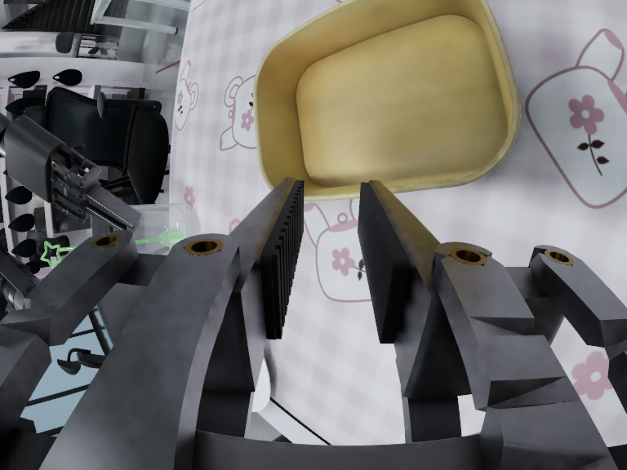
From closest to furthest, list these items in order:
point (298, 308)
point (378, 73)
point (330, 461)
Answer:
point (330, 461)
point (378, 73)
point (298, 308)

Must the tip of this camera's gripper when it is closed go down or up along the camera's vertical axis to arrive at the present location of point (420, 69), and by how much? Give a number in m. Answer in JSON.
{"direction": "up", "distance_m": 0.092}

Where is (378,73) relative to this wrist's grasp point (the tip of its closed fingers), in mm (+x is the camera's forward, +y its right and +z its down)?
(69, 36, -97)

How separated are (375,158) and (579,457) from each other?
196 mm

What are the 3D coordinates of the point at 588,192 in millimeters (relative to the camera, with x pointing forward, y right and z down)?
(116, 145, -22)

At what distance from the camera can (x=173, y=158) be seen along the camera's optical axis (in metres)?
0.415

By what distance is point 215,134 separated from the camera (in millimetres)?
330

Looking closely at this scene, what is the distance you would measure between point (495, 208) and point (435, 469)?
0.169 m

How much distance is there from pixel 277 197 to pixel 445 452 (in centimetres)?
7.6

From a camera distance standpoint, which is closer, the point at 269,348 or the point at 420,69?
the point at 420,69

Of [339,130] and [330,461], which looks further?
[339,130]

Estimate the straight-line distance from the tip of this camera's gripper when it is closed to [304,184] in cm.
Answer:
11.6

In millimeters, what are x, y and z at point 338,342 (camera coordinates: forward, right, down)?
(247, 21, 90)

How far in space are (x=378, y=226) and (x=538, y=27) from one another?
0.552 feet

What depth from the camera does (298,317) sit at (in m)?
0.276

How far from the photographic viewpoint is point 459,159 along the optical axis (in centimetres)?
15.9

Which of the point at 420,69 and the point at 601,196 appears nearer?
the point at 601,196

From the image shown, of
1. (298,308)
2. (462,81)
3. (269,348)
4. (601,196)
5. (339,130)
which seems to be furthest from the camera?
(269,348)

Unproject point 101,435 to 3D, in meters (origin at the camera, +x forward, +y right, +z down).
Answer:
(0.015, -0.015, 0.014)

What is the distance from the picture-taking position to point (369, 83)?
0.189 metres

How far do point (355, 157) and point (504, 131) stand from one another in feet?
0.329

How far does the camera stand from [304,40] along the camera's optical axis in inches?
7.24

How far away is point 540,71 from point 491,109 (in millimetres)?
40

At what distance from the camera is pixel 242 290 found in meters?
0.043

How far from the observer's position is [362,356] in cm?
23.2

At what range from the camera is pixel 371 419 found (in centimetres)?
23.4

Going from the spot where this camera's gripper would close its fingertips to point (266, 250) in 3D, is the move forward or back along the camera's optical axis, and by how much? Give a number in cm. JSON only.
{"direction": "back", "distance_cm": 5.8}
